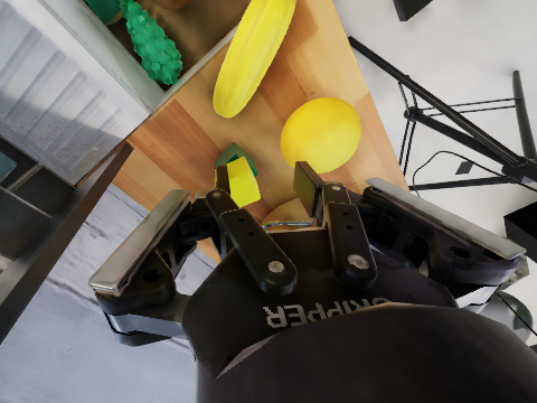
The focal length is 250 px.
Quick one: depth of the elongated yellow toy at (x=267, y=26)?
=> about 0.160 m
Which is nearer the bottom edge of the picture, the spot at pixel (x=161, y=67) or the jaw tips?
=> the jaw tips
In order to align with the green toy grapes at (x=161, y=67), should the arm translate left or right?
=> left
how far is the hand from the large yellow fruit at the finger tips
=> about 0.063 m
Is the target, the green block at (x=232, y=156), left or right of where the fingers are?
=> left
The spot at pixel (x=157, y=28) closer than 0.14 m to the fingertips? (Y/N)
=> N
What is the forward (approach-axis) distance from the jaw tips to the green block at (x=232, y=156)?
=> about 0.052 m
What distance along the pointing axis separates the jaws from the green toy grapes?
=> about 0.138 m
